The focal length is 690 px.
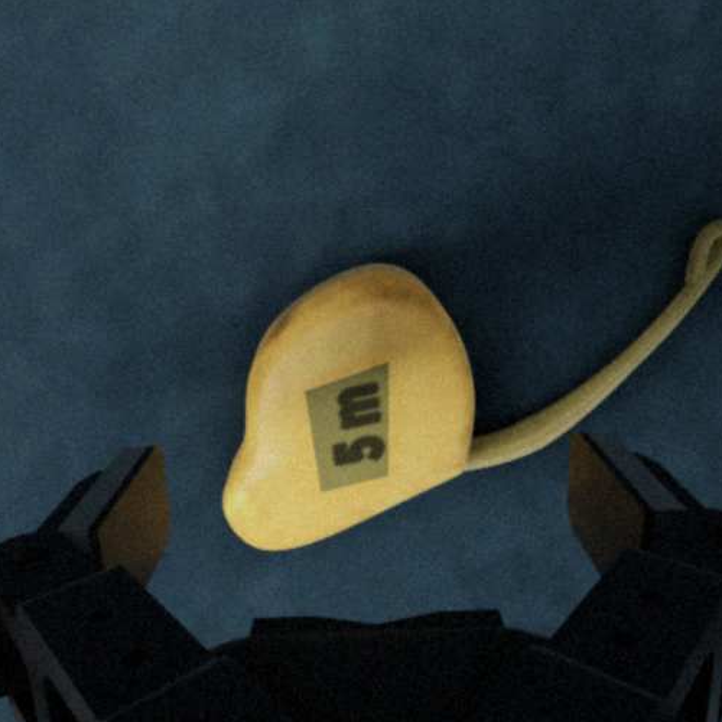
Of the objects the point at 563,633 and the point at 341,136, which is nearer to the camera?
the point at 563,633

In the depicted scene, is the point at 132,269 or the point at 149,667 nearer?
the point at 149,667

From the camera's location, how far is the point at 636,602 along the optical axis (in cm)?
7.6

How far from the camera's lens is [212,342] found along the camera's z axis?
0.753ft

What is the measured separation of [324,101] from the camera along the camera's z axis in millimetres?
210

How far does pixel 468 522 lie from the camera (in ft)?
0.833

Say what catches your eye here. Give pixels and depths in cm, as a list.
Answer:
- yellow tape measure [348,439]: 20.5 cm

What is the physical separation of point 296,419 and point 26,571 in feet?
0.365

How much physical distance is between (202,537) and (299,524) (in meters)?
0.055

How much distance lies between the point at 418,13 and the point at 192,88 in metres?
0.070

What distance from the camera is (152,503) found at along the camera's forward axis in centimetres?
13.6

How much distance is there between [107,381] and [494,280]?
0.437 ft

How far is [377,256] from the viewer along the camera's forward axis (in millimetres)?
224

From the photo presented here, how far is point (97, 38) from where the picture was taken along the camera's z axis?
202 mm

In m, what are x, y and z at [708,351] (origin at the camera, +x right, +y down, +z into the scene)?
(0.120, -0.003, 0.239)

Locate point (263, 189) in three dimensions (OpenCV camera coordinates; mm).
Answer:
(-30, -53, 216)

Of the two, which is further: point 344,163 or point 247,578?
point 247,578

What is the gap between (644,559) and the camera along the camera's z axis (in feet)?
0.277
